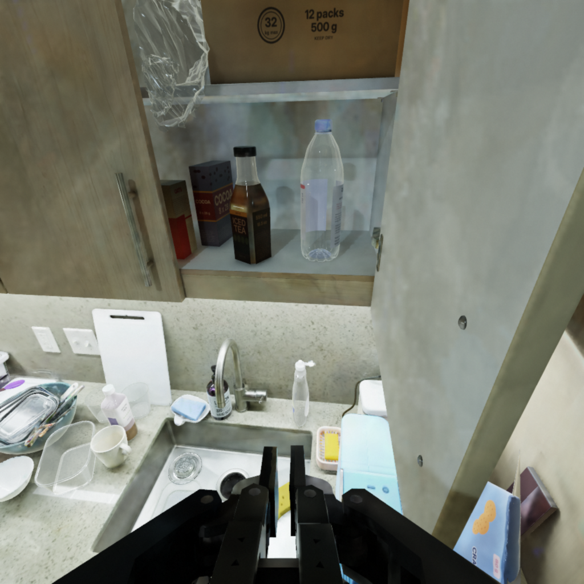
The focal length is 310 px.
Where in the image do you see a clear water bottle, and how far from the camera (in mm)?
(318, 199), 564 mm

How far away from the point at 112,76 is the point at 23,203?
301 mm

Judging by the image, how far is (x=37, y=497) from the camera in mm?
863

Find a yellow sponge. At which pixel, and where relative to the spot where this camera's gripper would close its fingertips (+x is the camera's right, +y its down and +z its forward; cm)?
(329,439), offset (12.1, 36.8, 79.3)

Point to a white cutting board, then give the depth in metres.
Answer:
(142, 350), 1.080 metres

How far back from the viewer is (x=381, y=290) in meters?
0.48

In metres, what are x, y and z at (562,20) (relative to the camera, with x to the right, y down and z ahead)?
(0.097, -0.097, 0.110)

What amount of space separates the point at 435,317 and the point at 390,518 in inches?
5.87

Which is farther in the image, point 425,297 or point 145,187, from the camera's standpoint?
point 145,187

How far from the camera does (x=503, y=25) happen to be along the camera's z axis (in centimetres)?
15.1

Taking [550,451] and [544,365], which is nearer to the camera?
[544,365]

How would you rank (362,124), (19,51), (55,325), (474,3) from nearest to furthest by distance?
(474,3)
(19,51)
(362,124)
(55,325)

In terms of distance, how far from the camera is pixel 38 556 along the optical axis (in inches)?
29.26

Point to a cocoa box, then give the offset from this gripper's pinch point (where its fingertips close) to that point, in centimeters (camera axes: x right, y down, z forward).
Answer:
[215, 197], offset (-16.4, -30.2, 50.6)

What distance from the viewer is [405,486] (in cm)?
28.3

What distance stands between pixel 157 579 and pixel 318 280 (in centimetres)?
51.3

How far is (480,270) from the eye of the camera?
162mm

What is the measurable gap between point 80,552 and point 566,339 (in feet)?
3.79

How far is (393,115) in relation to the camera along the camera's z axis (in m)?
0.54

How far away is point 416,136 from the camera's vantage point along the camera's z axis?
308mm

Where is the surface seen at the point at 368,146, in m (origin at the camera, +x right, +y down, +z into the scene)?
(0.176, -0.337, 0.714)
